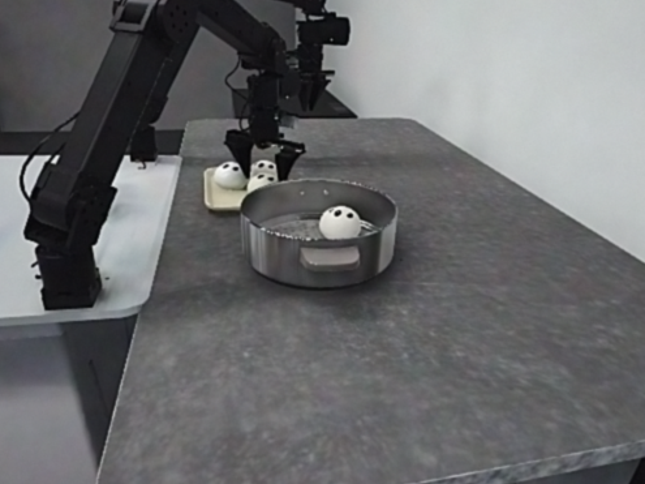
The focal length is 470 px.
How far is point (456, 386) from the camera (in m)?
0.496
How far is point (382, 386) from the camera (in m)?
0.492
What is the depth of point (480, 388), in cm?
49.6
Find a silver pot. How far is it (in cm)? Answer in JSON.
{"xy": [296, 244], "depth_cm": 61.3}
